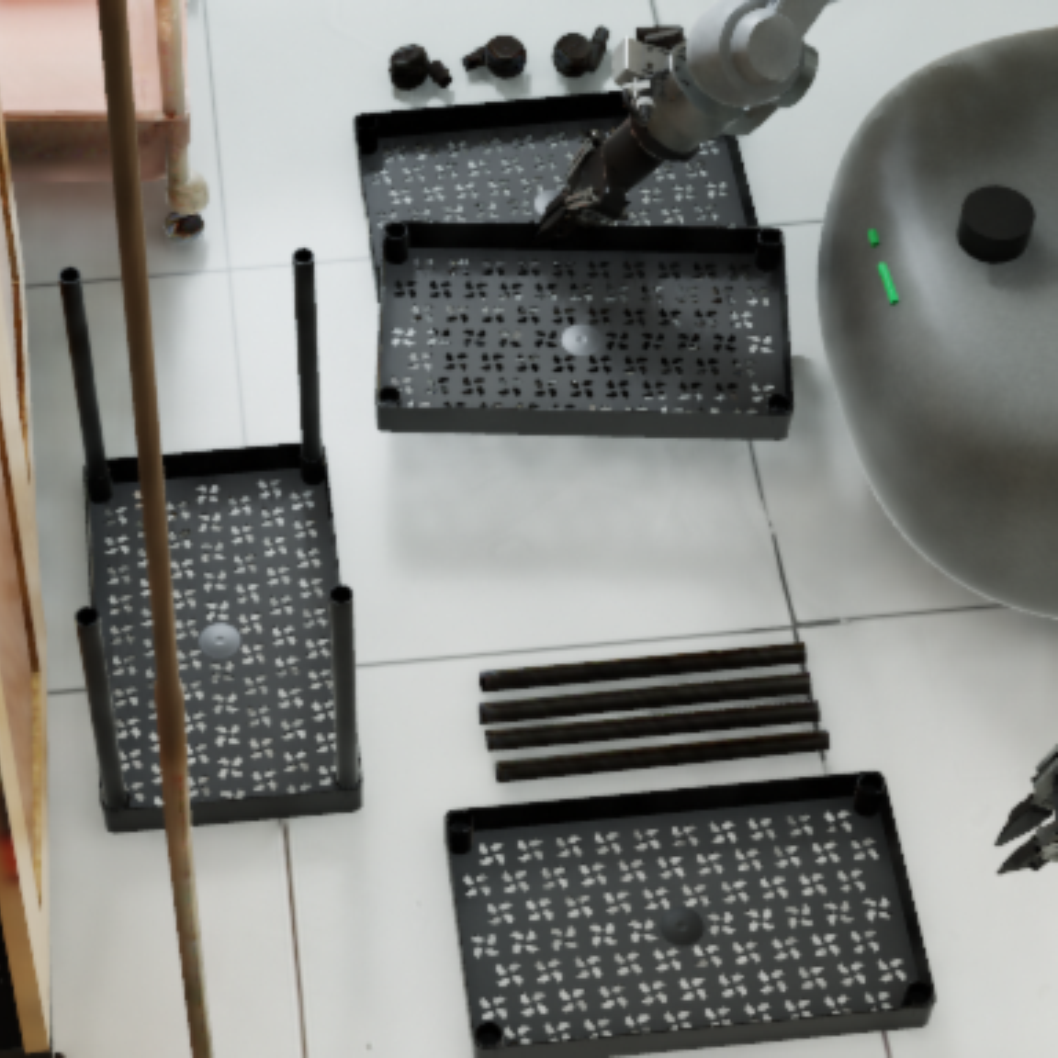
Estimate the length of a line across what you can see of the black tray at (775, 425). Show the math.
True size ~ 36.9 cm
Opposite edges: (377, 326), (790, 334)
Apparent size = sqrt((790 - 377)**2 + (334 - 326)**2) = 413 px
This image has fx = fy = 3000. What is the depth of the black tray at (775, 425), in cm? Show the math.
Depth = focal length * true size / apparent size = 3000 * 36.9 / 413 = 268.0 cm
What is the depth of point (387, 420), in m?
2.612
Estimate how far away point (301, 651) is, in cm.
257.1
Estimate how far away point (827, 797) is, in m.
2.474
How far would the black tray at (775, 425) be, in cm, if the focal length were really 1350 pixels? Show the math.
Depth = focal length * true size / apparent size = 1350 * 36.9 / 413 = 120.6 cm
